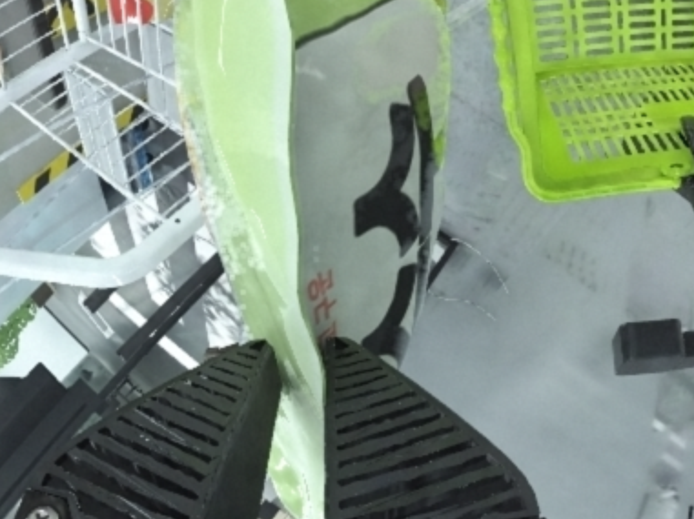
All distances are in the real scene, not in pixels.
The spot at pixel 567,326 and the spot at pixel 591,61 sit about 52.1 inches from each other.
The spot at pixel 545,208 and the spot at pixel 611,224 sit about 7.8 inches from each other.
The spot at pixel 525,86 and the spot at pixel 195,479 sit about 13.8 inches from each other.
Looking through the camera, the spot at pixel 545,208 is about 53.5 inches away.
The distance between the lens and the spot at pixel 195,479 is 2.3 inches.
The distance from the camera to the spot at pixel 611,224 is 49.4 inches.
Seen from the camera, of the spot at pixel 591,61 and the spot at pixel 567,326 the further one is the spot at pixel 567,326.
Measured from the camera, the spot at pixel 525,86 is 13.2 inches away.
